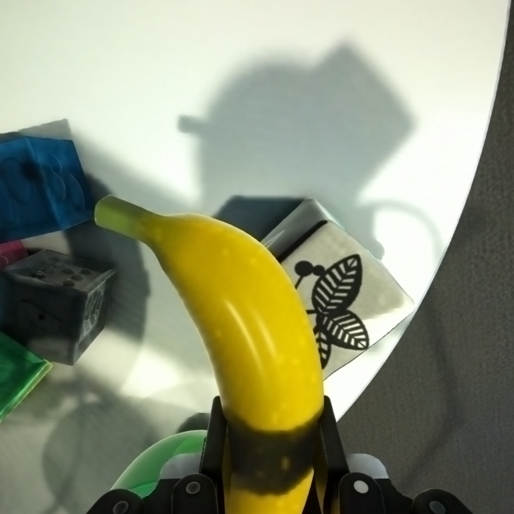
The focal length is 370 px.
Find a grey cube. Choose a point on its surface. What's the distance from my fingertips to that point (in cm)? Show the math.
Where the fingertips would meet: pixel (271, 414), depth ≈ 14.9 cm
Grey cube: pixel (37, 315), depth ≈ 23.3 cm
Forward = object depth − fingertip depth = 23.3 − 14.9 = 8.4 cm
Right of the fingertips ≈ -14.6 cm
Down from the fingertips ≈ -2.7 cm
Distance = √(forward² + right² + down²) = √(8.4² + (-14.6)² + (-2.7)²) = 17.1 cm
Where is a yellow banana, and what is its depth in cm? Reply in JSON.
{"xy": [263, 322], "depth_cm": 11.4}
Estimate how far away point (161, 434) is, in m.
0.321
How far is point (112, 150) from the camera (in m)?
0.255
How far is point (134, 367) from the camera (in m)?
0.302
